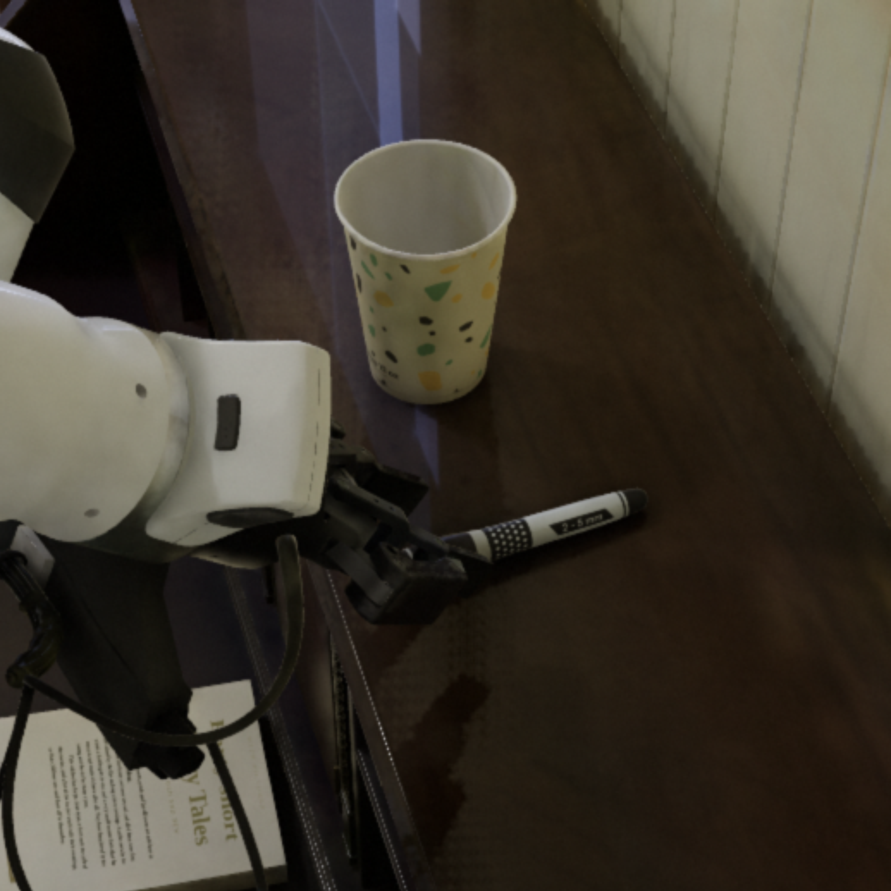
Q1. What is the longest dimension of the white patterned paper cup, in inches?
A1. 5.1

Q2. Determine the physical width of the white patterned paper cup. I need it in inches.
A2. 2.9

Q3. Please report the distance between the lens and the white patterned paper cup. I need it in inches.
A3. 44.7

